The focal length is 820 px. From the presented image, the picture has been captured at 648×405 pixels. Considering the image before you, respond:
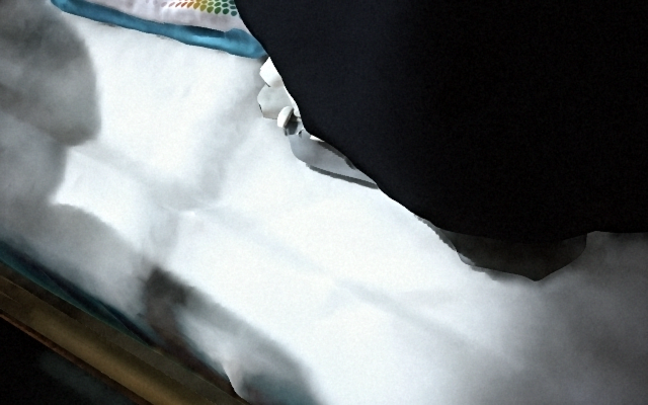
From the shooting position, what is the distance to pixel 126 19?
2.731 ft

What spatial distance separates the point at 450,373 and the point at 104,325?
1.454 feet

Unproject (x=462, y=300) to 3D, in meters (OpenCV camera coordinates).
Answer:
(0.105, 0.074, 0.621)

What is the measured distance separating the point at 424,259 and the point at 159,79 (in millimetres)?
329

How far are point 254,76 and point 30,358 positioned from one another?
87.2cm

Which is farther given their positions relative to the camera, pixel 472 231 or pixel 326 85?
pixel 326 85

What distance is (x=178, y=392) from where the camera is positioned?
80.5 centimetres

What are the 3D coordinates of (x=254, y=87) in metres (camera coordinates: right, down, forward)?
(-0.065, -0.107, 0.762)

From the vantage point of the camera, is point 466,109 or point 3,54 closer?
point 466,109

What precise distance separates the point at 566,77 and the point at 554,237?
11.4cm

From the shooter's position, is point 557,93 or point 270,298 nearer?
point 557,93

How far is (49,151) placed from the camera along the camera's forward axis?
77.2cm

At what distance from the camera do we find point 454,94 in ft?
1.956

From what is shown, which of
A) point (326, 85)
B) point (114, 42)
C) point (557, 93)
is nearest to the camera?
point (557, 93)

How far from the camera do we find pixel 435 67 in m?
0.593

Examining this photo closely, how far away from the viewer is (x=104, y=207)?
2.400 feet

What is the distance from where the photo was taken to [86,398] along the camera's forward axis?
1357 mm

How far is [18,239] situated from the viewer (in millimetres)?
739

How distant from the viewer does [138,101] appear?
78.8 cm

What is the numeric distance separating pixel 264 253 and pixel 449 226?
6.21 inches

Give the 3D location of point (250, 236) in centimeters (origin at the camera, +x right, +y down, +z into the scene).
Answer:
(-6.1, 2.8, 68.1)

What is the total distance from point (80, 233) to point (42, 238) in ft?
0.121

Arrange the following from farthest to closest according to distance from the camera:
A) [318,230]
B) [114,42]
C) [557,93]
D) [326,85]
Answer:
[114,42], [318,230], [326,85], [557,93]
